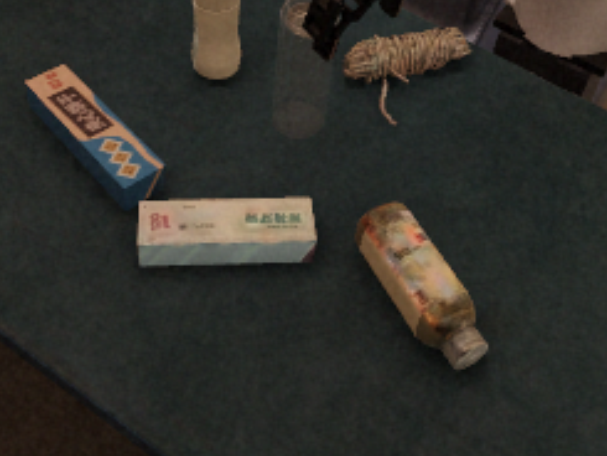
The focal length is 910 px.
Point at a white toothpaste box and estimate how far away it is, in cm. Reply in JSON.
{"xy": [256, 226], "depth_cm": 97.0}
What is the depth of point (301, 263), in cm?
99.0
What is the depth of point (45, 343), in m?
0.90
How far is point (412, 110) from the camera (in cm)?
117.1
